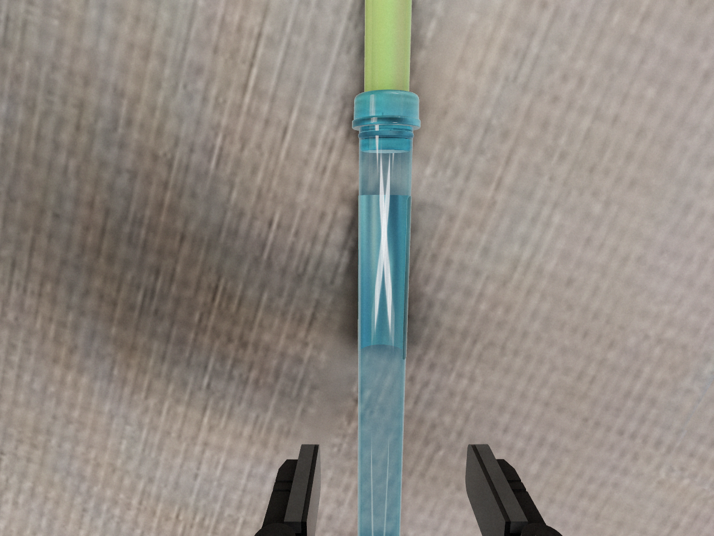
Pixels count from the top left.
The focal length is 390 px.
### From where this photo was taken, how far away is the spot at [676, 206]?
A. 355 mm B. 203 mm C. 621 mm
B.

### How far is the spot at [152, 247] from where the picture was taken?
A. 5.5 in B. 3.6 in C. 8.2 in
C.

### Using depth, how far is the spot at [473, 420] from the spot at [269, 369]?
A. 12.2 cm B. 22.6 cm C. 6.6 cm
A.

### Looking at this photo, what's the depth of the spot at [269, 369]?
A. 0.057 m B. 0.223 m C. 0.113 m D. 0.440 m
B.

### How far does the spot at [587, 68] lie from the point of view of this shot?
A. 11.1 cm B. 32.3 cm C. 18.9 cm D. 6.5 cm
C.

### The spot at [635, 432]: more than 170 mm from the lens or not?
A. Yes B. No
A.

